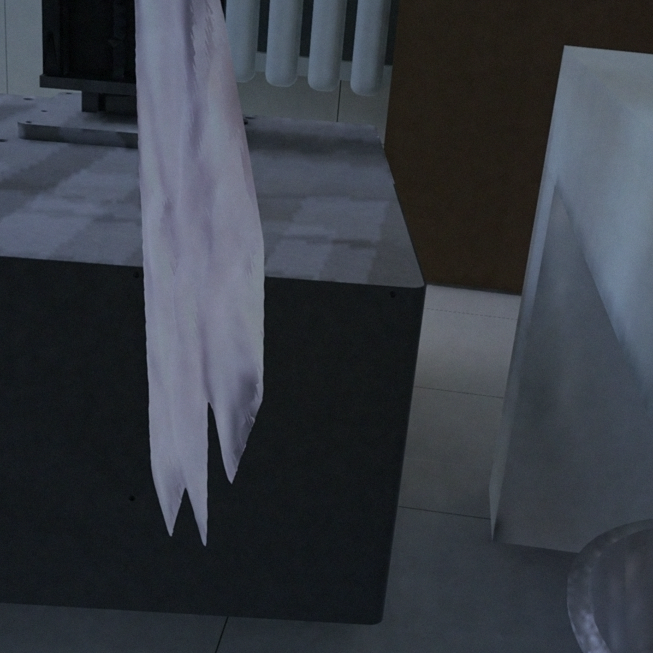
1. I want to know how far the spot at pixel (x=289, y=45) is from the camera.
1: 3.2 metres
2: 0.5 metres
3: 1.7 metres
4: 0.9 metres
3
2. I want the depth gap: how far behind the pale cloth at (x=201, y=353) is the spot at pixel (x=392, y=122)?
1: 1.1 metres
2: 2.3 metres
1
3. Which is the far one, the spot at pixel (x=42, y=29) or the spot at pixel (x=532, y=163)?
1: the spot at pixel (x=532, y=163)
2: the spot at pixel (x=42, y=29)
1
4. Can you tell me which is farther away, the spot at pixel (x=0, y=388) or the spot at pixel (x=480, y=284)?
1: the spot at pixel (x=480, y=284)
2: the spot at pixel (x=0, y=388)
1
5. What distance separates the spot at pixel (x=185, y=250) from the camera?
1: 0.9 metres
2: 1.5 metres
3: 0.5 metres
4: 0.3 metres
3
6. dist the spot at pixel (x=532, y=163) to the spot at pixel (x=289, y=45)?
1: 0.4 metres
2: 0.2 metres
1
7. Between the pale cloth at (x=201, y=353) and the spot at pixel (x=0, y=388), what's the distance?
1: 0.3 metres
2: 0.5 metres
1
